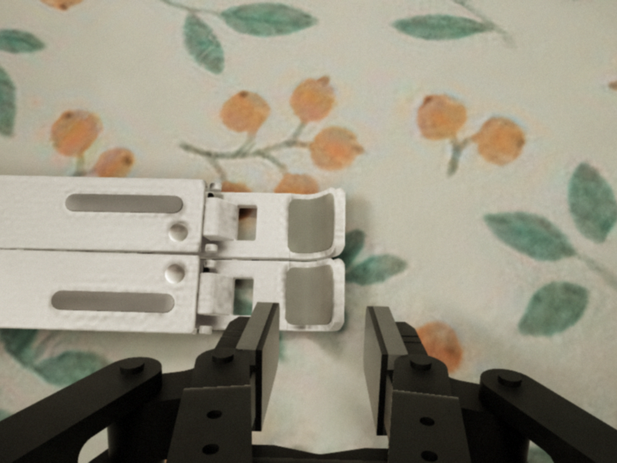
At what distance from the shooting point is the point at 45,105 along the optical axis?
8.93 inches

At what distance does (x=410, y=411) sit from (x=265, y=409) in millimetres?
58

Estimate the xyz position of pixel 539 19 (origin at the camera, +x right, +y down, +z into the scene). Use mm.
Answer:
(113, -103, 231)

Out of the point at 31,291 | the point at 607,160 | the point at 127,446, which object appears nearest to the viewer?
the point at 127,446

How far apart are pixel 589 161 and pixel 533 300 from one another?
0.070 m

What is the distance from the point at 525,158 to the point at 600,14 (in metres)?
0.087

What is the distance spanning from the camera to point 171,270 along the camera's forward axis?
19.0 centimetres

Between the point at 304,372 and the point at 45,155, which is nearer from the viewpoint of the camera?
the point at 304,372

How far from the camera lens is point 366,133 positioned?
0.220 m

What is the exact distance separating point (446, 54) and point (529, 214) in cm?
8.5

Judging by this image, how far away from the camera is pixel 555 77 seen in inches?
8.82

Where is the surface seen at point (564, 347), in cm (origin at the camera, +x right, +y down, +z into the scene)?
(10.6, 4.8, 19.6)

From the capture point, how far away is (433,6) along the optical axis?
234mm

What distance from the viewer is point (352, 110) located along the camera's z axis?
0.731ft

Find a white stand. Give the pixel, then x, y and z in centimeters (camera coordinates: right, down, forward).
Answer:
[13, 243], at (-11.5, 0.5, 19.4)

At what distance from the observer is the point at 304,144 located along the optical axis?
0.220m

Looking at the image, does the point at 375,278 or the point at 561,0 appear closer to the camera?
the point at 375,278

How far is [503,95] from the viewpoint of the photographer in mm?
223
